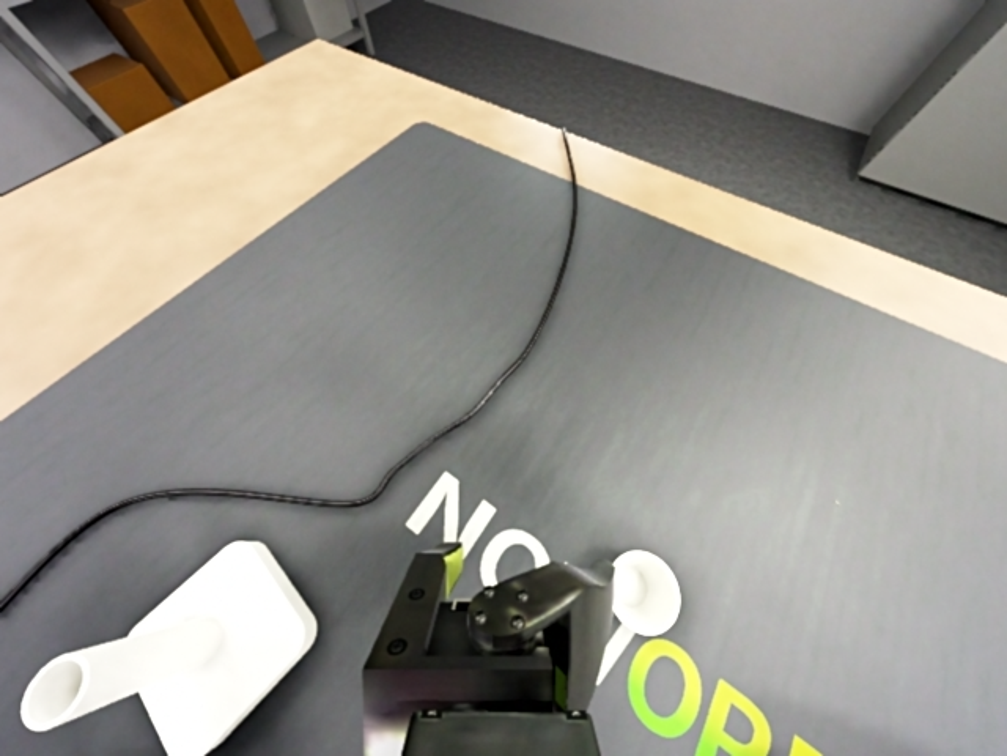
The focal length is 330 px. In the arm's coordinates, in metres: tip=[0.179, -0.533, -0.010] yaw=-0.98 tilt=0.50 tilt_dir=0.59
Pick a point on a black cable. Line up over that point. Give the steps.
Black cable: at (403, 463)
Where the gripper would land: (500, 544)
Offset right in the picture ~ -0.064 m
Offset up in the picture ~ 0.048 m
Picture right, in the arm's axes = (cos(yaw), sin(yaw)) = (cos(-0.98), sin(-0.98)) = (0.557, -0.830)
Picture up, in the arm's axes = (-sin(yaw), cos(yaw)) = (0.830, 0.557)
Move = offset right * picture right + offset up * picture up = -0.064 * (0.557, -0.830) + 0.048 * (0.830, 0.557) = (0.004, 0.080) m
New position = tip + move = (0.179, -0.533) + (0.004, 0.080) = (0.183, -0.453) m
Length of the move = sqrt(0.004**2 + 0.080**2) = 0.080 m
Already lined up (within 0.02 m)? 0.080 >= 0.02, so no
